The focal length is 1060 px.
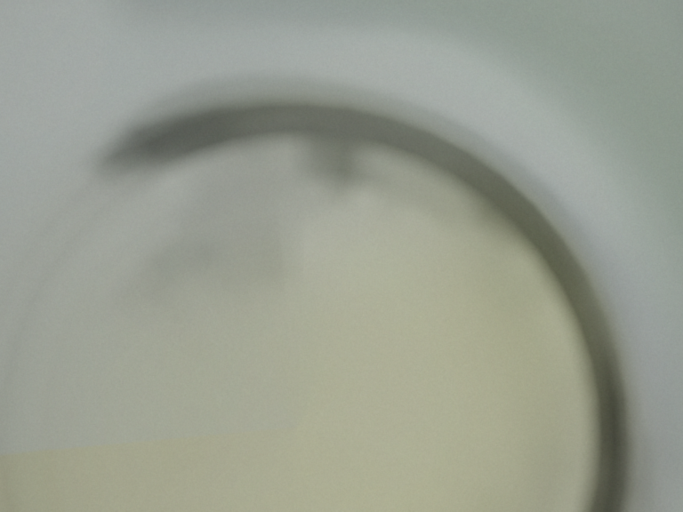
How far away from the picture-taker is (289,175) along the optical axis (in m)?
0.129

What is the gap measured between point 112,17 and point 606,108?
3.9cm

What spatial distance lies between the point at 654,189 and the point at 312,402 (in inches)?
2.20

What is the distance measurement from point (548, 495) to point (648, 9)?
7.6 cm

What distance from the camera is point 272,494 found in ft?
0.411

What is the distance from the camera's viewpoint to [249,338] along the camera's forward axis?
0.417 feet

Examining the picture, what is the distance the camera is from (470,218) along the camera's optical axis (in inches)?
5.02

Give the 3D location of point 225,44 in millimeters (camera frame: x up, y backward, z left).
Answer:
(19, -97, 11)

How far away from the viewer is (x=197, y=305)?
128mm

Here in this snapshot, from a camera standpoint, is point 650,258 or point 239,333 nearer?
point 650,258

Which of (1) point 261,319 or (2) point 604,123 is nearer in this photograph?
(2) point 604,123

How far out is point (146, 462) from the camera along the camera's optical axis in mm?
126

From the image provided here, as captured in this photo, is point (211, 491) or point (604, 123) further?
point (211, 491)

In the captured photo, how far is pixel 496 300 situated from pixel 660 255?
3.7 centimetres

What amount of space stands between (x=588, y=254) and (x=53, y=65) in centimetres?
5.9

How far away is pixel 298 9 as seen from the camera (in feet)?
0.289

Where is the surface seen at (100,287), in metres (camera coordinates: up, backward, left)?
(-0.004, -0.128, 0.029)

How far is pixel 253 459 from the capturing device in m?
0.126

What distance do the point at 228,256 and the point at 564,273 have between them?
40mm

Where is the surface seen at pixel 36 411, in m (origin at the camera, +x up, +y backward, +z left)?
(-0.019, -0.126, 0.037)

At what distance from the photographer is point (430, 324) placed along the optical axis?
0.127 metres
